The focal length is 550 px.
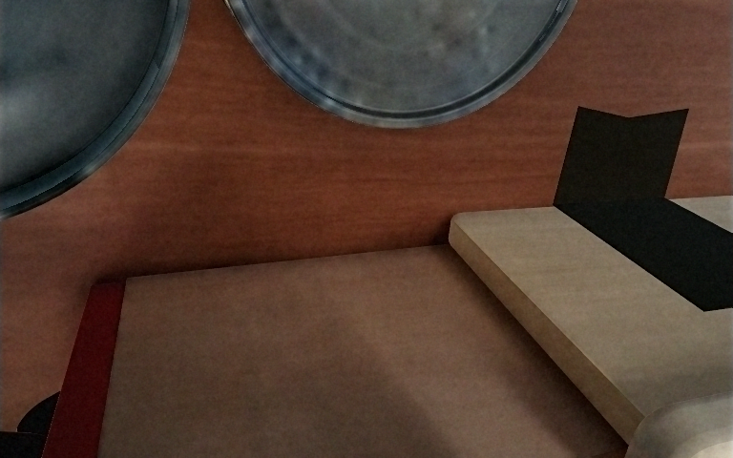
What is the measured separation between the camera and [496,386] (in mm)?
121

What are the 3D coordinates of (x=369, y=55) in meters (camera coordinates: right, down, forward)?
(0.001, -0.029, 0.094)

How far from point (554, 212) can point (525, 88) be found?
4.2cm

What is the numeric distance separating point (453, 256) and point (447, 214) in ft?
0.044

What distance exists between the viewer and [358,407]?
0.114 metres

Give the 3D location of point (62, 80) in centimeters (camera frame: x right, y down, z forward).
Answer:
(-3.3, -1.6, 6.0)

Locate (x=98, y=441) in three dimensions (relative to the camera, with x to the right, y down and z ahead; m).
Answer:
(-0.050, 0.040, 0.104)

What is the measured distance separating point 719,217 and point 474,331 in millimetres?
107

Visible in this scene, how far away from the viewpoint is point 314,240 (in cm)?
16.6

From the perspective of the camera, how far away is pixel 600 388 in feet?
0.359

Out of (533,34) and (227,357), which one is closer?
(533,34)

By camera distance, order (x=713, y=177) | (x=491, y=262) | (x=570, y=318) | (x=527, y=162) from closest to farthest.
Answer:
1. (x=570, y=318)
2. (x=491, y=262)
3. (x=527, y=162)
4. (x=713, y=177)

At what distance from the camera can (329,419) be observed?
0.111 meters

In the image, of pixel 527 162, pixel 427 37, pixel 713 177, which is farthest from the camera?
pixel 713 177

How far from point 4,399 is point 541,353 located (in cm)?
15.0

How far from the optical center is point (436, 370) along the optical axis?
0.410 ft

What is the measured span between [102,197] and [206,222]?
2.7 cm

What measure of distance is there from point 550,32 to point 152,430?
0.344 feet

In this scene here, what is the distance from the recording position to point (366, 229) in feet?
0.555

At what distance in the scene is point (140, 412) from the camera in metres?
0.110

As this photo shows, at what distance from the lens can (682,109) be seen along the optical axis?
0.183 meters

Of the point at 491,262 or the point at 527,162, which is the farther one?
the point at 527,162

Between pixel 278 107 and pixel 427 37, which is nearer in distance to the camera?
pixel 427 37
